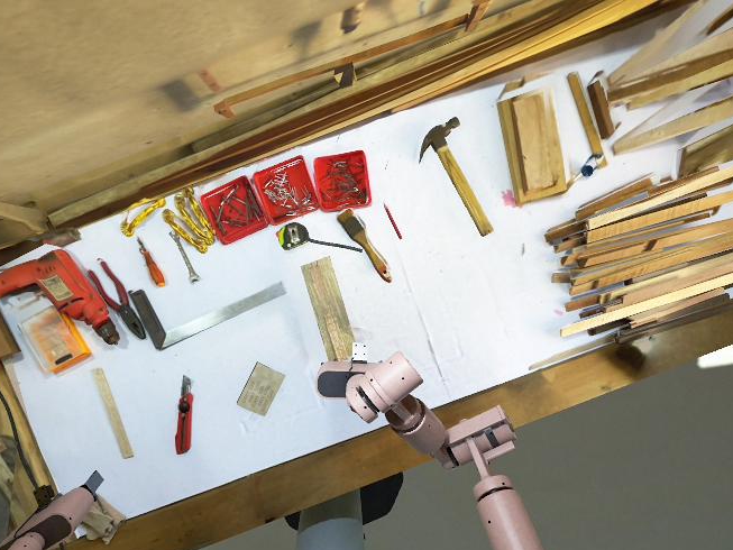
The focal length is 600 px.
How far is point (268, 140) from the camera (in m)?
1.249
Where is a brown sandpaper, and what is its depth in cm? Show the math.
Position in the image: (264, 378)
Edge pixels: (250, 410), (271, 368)
Apparent span = √((271 - 250)² + (410 - 368)²) = 47 px
Actual span ≈ 10.4 cm
Depth = focal length · actual span / apparent span = 600 · 10.4 / 47 = 132.8 cm
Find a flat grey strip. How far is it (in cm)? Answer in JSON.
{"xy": [170, 338], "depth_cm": 130.5}
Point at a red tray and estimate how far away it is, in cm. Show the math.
Position in the image: (241, 191)
Edge pixels: (222, 185), (246, 236)
Apparent span = √((246 - 222)² + (236 - 185)²) = 56 px
Actual span ≈ 11.7 cm
Depth = focal length · actual span / apparent span = 600 · 11.7 / 56 = 125.4 cm
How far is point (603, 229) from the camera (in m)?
1.293
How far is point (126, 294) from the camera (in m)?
1.283
